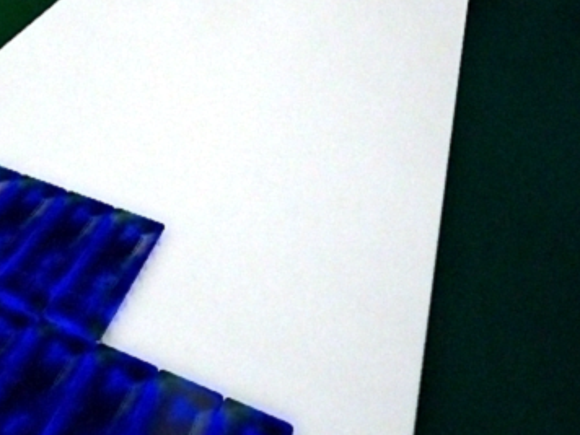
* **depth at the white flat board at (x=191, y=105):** 28.3cm
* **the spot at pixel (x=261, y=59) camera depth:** 31.8cm
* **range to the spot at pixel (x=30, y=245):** 21.0cm
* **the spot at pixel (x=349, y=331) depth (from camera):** 21.4cm
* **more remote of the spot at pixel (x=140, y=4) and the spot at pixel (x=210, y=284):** The spot at pixel (x=140, y=4)
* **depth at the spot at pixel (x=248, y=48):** 32.4cm
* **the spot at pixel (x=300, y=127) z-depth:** 28.4cm
